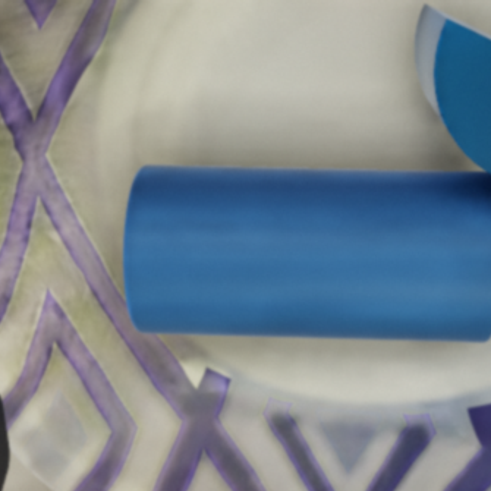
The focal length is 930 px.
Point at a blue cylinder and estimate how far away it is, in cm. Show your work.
Location: (200, 270)
Edge pixels: (311, 338), (315, 168)
Apparent size = √((315 − 311)² + (338 − 168)²) = 170 px
Actual size ≈ 2.8 cm
Distance from the camera = focal length × actual size / apparent size = 930 × 2.8 / 170 = 15.3 cm
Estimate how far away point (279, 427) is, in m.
0.178
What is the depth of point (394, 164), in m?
0.170
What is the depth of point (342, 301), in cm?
14.8
